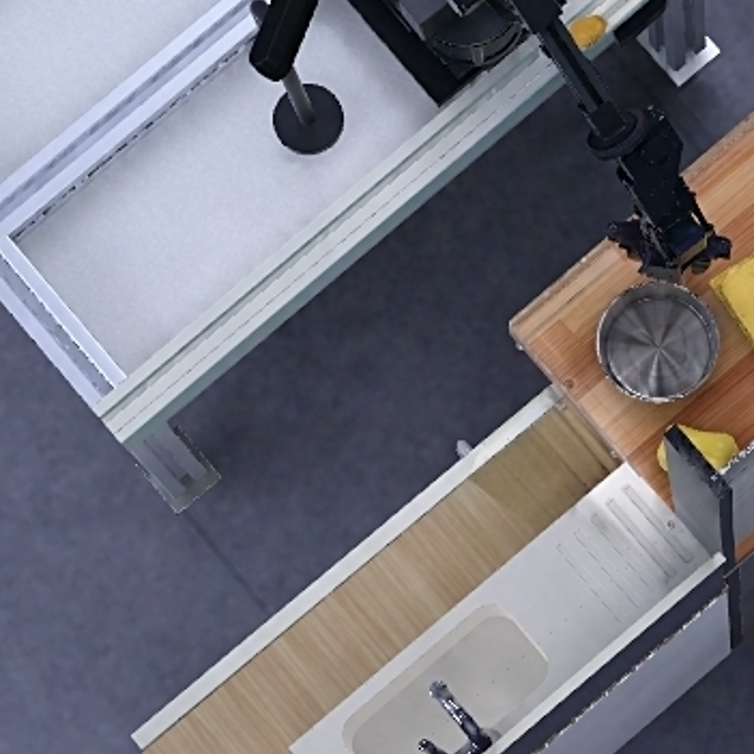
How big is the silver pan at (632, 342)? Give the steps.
Physical size ≈ 10.1 cm
Edge pixels: (602, 369), (712, 314)
Apparent size = √((712 − 602)² + (369 − 314)²) = 123 px
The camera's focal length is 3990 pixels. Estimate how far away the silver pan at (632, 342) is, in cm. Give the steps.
Depth = focal length × physical size ÷ apparent size = 3990 × 10.1 ÷ 123 = 327.6 cm
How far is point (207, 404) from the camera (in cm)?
382.5
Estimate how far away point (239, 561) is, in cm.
378.6
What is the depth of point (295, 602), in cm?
332.0
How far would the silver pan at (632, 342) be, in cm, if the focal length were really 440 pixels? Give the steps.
Depth = focal length × physical size ÷ apparent size = 440 × 10.1 ÷ 123 = 36.1 cm
